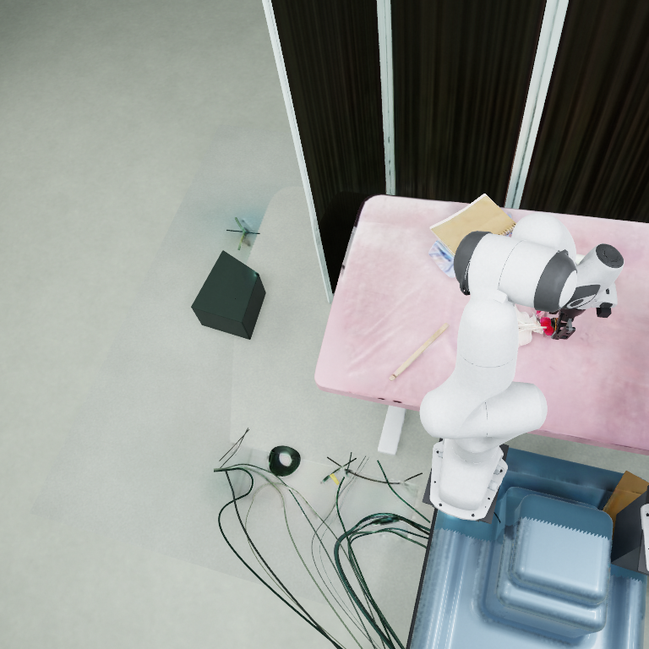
**Question:** Camera distance of point (x=499, y=133)? (Unit: centimetres) Digits only.
**Answer:** 229

**Question:** Is the wooden stick near (x=408, y=361) farther from the camera than the dark box near (x=231, y=312), or is it the other way around?
**Answer:** dark box

**Question:** Assess if point (x=431, y=395) is at a larger distance from the camera than point (x=554, y=317). (yes/no)
**Answer:** no

**Question:** What distance is the blue package near (x=443, y=258) from the camera at? (Unit: centimetres) Digits only.
**Answer:** 182

**Question:** What's the range from the camera to point (x=555, y=85)? (Unit: centimetres) Digits only.
**Answer:** 204

**Question:** Next, the distance between point (x=499, y=133) and the dark box near (x=231, y=312). (Unit: centimetres) Digits only.
**Answer:** 124

**Question:** What depth does the camera see point (x=219, y=317) at? (Unit: centimetres) Digits only.
**Answer:** 259

**Question:** Give me the range from the camera to point (x=569, y=260). (Unit: centimetres) Digits only.
**Answer:** 107

